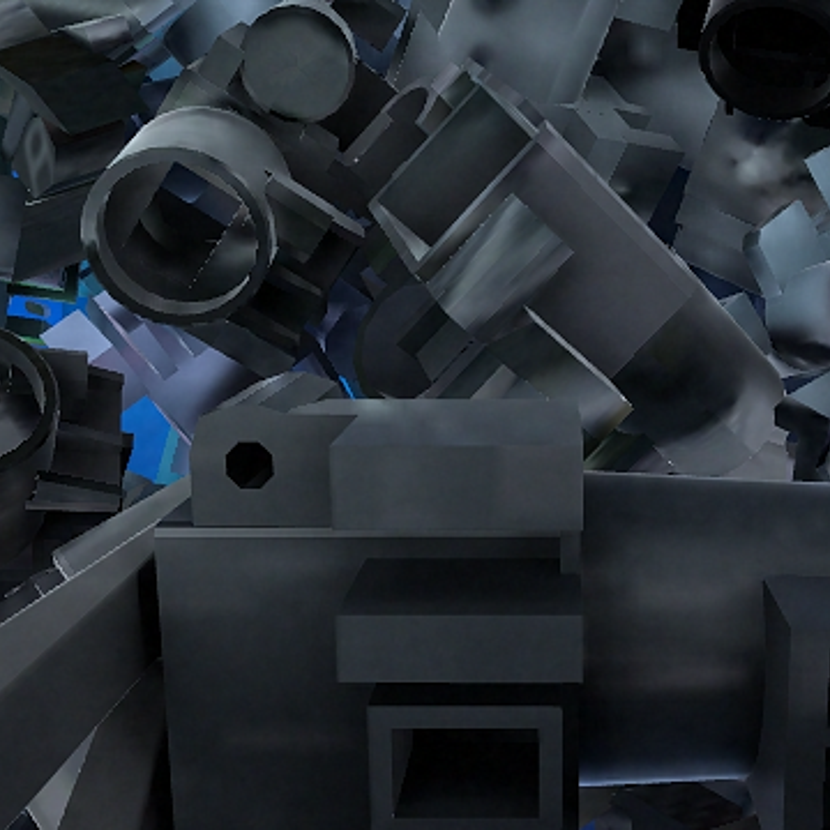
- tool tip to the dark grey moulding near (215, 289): 7.9 cm.
